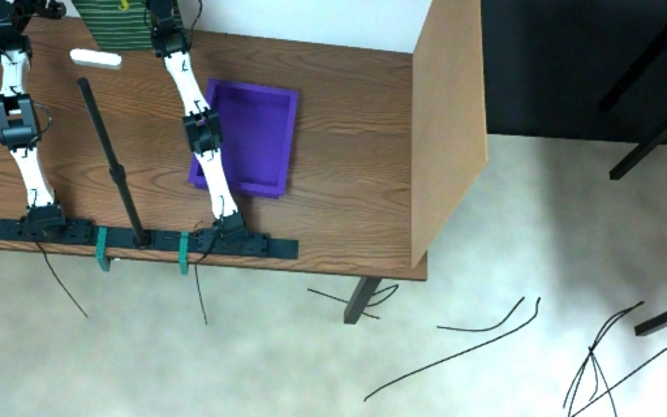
Compute the depth of the surface at <343, 334> in camera coordinates. 2.82 m
Report the point-to-point distance between the surface at <343, 334> and the surface at <317, 16>. 1.24 m
Tell me if the surface at <317, 16> is beyond 1.7 m from the camera. True or false? true
How far away does the surface at <150, 170> sit from the point where this was shot? 2.20 m
How far is the surface at <302, 106> from where the picture was taken? 2.35 m
